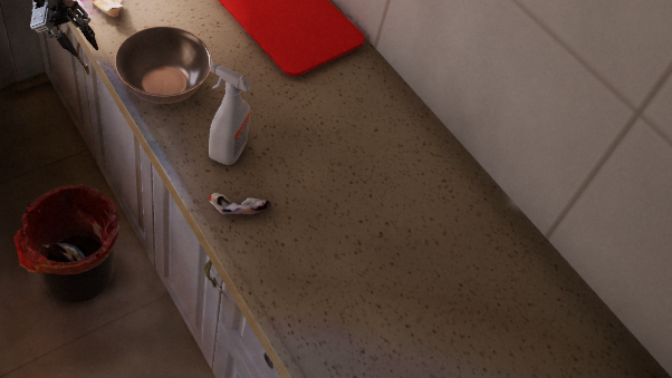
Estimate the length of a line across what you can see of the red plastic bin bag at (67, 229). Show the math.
Physical size ~ 25.9 cm
Edges: (20, 229), (119, 229)
Size in the image = 119 - 20 = 99 px
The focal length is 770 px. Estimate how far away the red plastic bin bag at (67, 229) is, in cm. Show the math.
Depth = focal length * physical size / size in the image = 770 * 25.9 / 99 = 201.4 cm
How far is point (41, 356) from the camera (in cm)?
211.5
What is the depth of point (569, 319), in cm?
146.1
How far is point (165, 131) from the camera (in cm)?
165.3
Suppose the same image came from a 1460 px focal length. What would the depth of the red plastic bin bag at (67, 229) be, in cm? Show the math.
Depth = focal length * physical size / size in the image = 1460 * 25.9 / 99 = 382.0 cm
